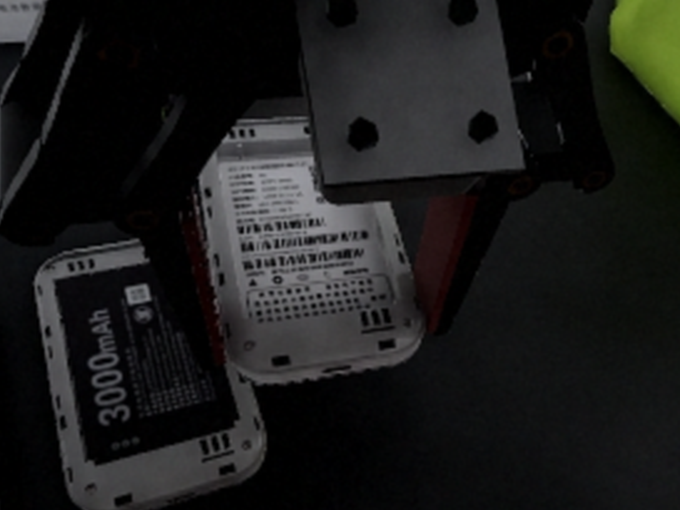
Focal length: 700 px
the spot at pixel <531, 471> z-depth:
0.25 metres.
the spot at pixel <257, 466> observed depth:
0.25 metres.
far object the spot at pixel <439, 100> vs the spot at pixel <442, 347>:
The spot at pixel <442, 347>.
